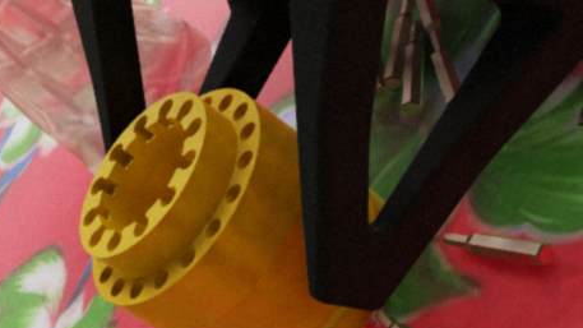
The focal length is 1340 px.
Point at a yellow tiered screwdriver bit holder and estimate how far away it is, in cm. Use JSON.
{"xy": [176, 180], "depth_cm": 25.4}
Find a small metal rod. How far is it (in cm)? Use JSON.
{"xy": [415, 31], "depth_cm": 30.4}
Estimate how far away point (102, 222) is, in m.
0.271
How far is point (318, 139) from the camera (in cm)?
22.5
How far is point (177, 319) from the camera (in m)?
0.262
